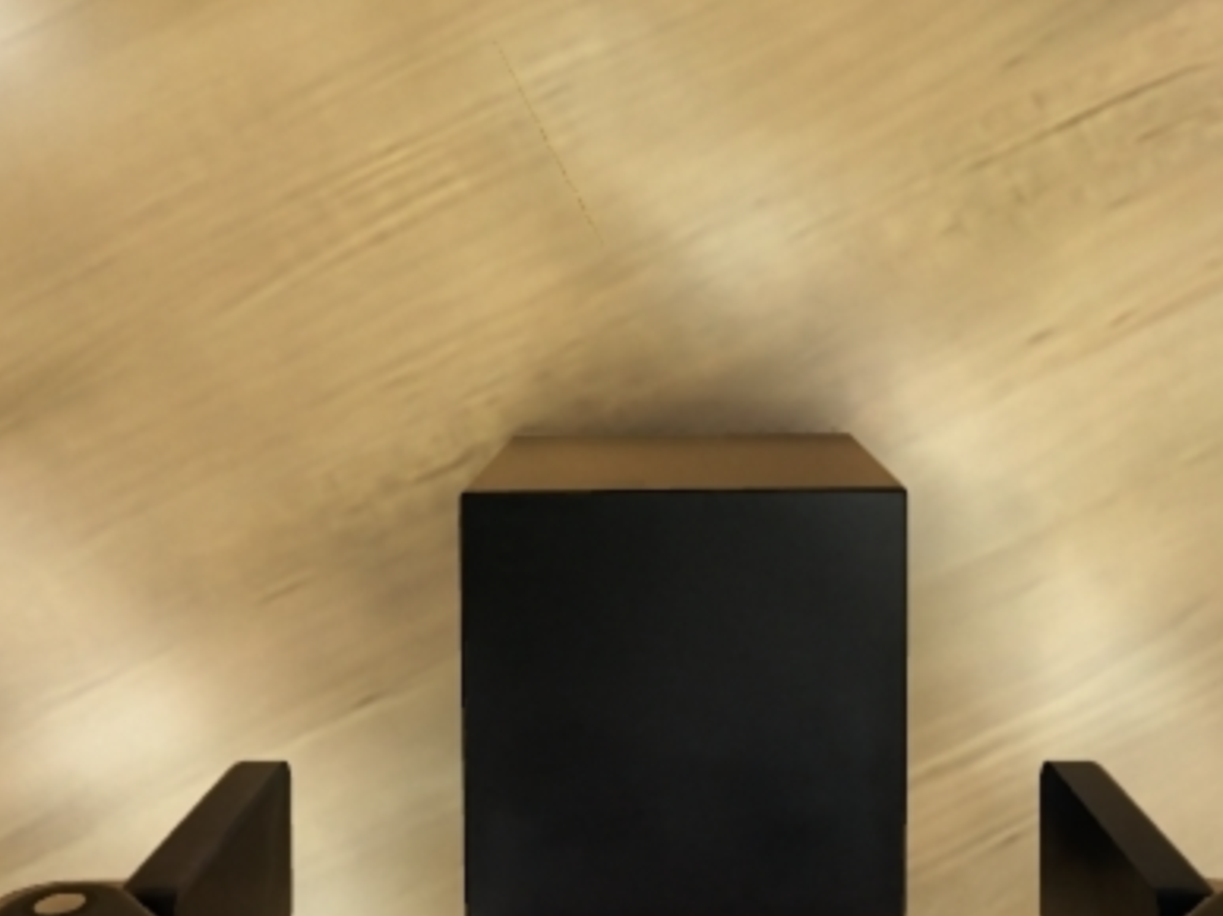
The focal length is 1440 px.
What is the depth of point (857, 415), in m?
0.277
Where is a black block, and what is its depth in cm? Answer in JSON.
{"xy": [734, 671], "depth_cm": 21.1}
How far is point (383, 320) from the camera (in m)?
0.276
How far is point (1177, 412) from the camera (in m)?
0.277
